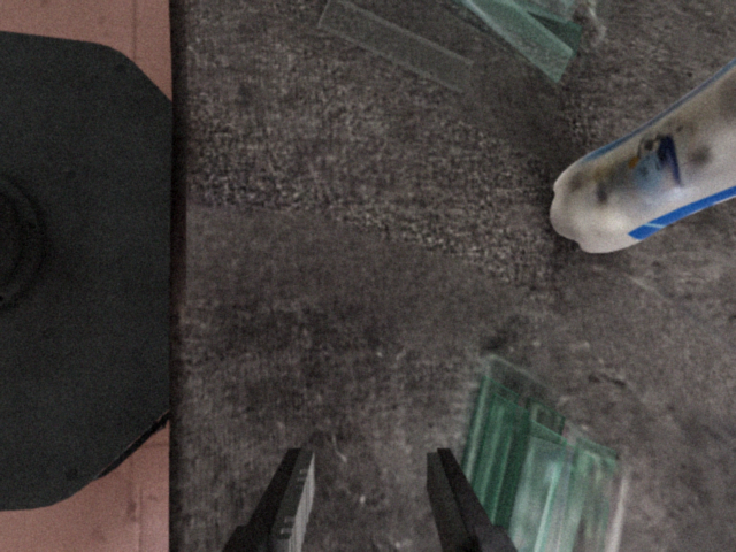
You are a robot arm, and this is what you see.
Forward distance along the gripper's pointing direction, fingertips to the white water bottle at x=694, y=179? -> about 8.8 centimeters
Forward distance along the gripper's pointing direction, fingertips to the glass strip at x=506, y=18? -> about 20.7 centimeters
Forward distance along the gripper's pointing direction, fingertips to the clear glass strip at x=401, y=53? -> about 18.7 centimeters
